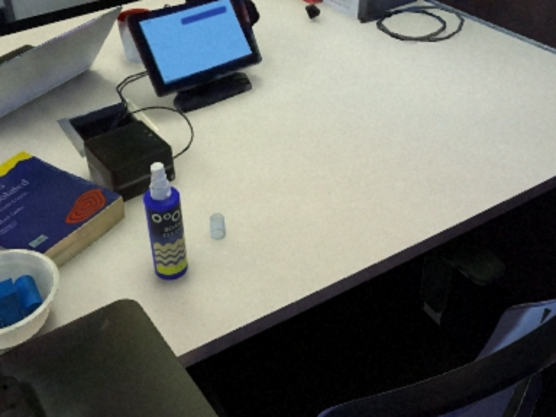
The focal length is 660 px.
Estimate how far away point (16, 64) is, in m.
1.212
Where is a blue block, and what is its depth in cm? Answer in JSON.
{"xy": [3, 290], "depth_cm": 86.8}
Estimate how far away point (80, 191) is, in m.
1.074
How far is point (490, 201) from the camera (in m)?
1.075
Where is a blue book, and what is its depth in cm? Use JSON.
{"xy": [45, 209], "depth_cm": 104.0}
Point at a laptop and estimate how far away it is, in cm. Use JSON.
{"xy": [41, 73], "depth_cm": 133.9}
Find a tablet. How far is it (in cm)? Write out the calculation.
Location: (196, 55)
Edges: (182, 4), (213, 104)
Size in pixels = √((213 - 182)² + (104 - 4)²) = 105 px
Actual size ≈ 21.8 cm
Depth = focal length · actual size / size in pixels = 660 · 21.8 / 105 = 137.0 cm
